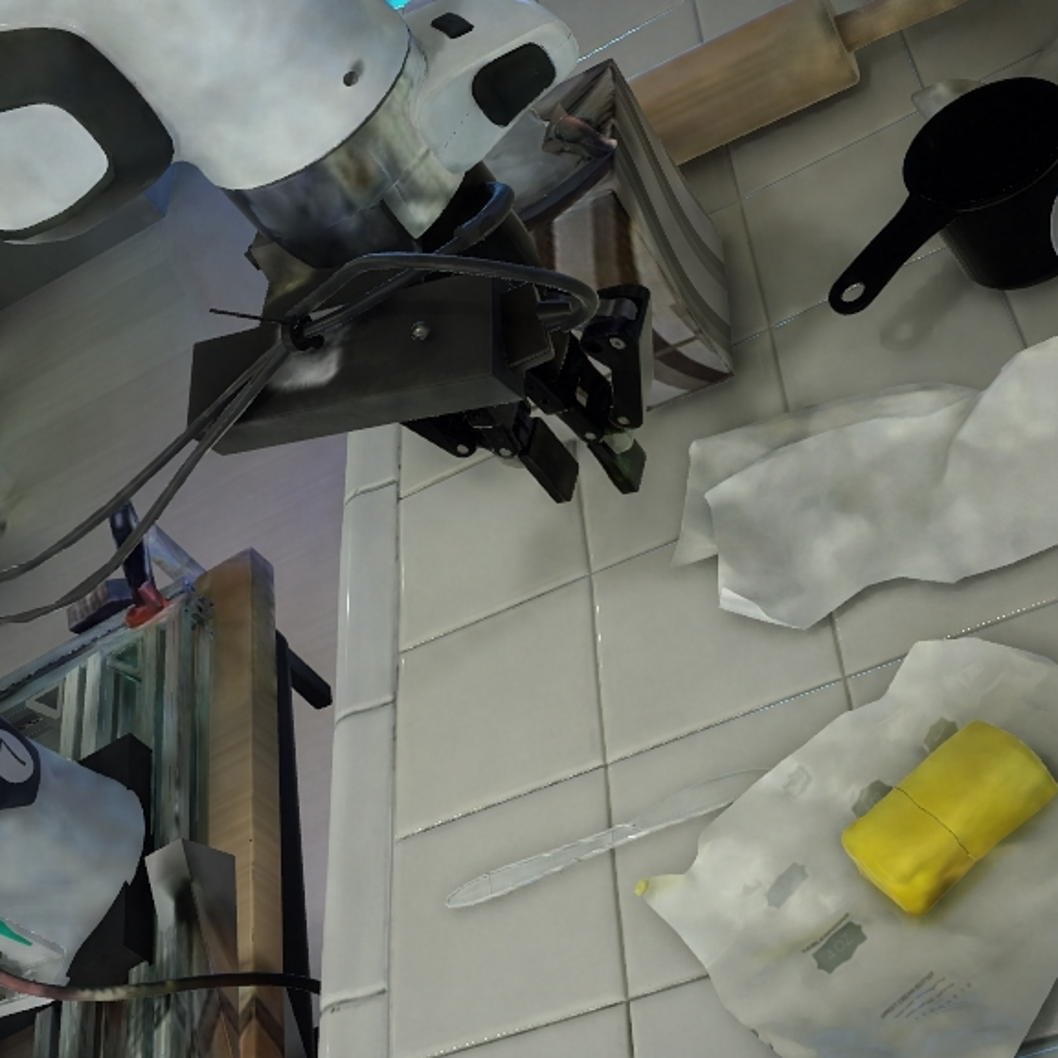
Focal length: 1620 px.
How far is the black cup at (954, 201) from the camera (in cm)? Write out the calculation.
Physical span ≈ 7.8 cm
Endpoints: (940, 108), (966, 276)
Span in pixels = √((966 − 940)² + (276 − 108)²) = 170 px
Depth = focal length × physical span / span in pixels = 1620 × 7.8 / 170 = 74.3 cm
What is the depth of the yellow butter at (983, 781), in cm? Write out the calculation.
Physical span ≈ 4.0 cm
Endpoints: (940, 822), (1024, 745)
Span in pixels = √((1024 − 940)² + (822 − 745)²) = 114 px
Depth = focal length × physical span / span in pixels = 1620 × 4.0 / 114 = 56.8 cm
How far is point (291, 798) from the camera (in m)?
1.185
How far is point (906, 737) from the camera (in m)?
0.621
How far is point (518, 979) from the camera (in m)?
0.664
